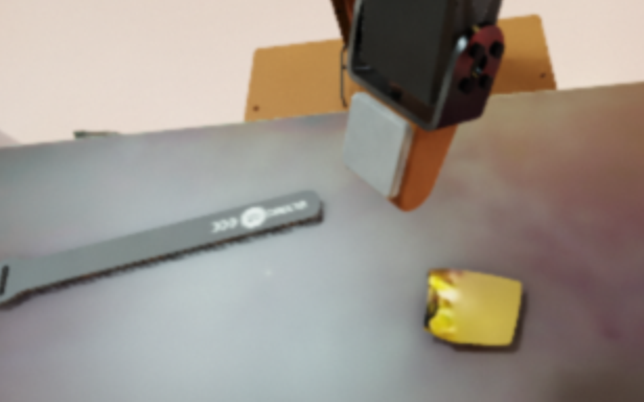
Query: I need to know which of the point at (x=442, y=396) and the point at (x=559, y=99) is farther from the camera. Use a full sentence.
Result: When the point at (x=442, y=396) and the point at (x=559, y=99) are compared by camera distance, the farther is the point at (x=559, y=99).
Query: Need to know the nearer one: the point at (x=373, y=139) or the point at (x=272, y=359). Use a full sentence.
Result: Measured from the camera, the closer of the point at (x=373, y=139) and the point at (x=272, y=359) is the point at (x=373, y=139).
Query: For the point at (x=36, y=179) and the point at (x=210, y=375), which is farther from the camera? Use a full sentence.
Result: Of the point at (x=36, y=179) and the point at (x=210, y=375), the camera is farther from the point at (x=36, y=179).
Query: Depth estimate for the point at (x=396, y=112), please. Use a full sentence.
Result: The z-distance from the camera to the point at (x=396, y=112) is 13.6 cm.
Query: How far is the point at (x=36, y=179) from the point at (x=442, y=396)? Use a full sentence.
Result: Going straight from the point at (x=36, y=179) to the point at (x=442, y=396) covers 30.5 cm.
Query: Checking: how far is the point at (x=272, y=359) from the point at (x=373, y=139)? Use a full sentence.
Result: The estimated distance from the point at (x=373, y=139) to the point at (x=272, y=359) is 15.7 cm.
